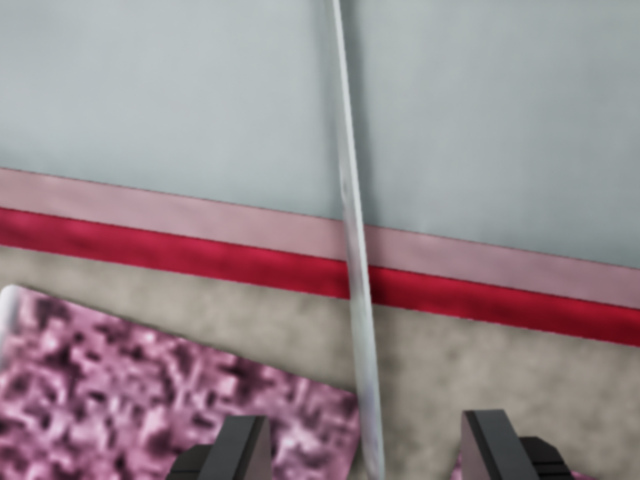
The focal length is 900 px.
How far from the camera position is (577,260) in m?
0.194

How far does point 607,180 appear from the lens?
0.191 metres

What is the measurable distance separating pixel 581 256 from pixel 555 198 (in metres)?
0.014

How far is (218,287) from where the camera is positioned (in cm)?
20.2

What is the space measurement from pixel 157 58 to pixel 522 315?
9.6cm

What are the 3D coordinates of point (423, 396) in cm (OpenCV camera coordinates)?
(2.3, 3.5, 20.3)

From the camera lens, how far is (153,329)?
0.663 feet

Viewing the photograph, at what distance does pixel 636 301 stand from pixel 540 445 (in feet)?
0.211

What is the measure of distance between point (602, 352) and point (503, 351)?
0.072 feet

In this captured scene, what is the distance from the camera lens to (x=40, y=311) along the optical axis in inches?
7.99

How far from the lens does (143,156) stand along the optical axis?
0.642 feet

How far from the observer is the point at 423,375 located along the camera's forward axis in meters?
0.203

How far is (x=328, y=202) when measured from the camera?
19.5 centimetres

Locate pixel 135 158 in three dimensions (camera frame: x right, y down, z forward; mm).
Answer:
(-40, -18, 196)
